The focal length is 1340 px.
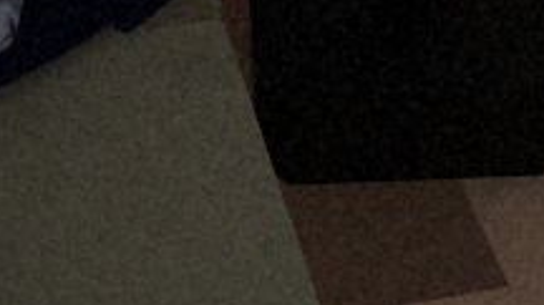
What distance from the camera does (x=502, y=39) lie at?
2.547 metres

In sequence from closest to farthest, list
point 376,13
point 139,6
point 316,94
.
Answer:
point 139,6 → point 316,94 → point 376,13

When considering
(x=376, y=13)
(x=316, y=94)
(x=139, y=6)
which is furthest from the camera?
(x=376, y=13)

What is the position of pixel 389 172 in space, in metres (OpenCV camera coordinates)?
(0.222, 0.038, 2.552)

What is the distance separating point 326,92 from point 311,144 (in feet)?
0.366

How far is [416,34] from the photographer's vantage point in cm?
255.8

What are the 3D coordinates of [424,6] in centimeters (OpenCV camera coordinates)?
(29.0, -27.8, 257.4)

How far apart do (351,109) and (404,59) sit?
0.156m

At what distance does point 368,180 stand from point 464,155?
186 mm

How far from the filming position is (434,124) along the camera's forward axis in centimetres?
247.3

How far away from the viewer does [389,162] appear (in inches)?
99.75

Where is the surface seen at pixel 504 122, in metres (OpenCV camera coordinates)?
(0.427, -0.055, 2.479)

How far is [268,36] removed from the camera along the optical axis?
2.552 meters

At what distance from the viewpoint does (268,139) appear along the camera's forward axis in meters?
2.528

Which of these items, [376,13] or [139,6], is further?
[376,13]

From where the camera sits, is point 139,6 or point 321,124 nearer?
point 139,6

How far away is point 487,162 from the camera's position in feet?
8.362

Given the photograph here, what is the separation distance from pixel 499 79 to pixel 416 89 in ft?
0.510

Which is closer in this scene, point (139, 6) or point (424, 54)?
point (139, 6)

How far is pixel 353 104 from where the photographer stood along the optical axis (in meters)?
2.426

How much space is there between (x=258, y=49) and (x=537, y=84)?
517 mm

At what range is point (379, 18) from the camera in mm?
2591

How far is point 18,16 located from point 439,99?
0.929m
